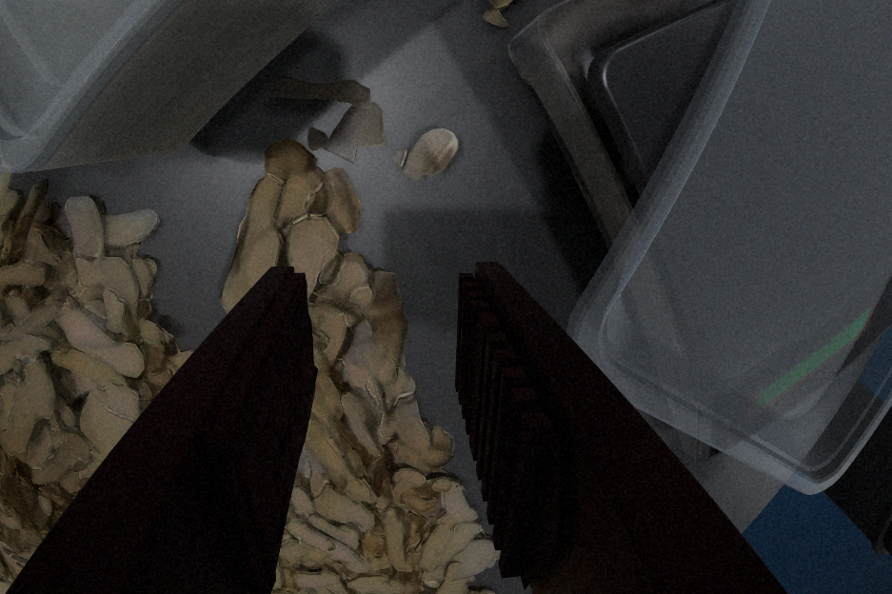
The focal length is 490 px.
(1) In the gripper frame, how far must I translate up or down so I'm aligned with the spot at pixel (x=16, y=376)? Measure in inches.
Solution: 3.5 down
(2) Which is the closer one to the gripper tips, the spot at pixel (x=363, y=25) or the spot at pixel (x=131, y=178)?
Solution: spot at pixel (x=363, y=25)
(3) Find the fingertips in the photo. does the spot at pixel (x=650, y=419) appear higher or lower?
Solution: lower
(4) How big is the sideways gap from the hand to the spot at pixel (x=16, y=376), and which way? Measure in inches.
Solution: 8.6 left
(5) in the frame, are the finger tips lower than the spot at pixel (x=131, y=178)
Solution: yes
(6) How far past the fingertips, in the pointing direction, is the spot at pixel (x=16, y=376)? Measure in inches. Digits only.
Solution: 4.9
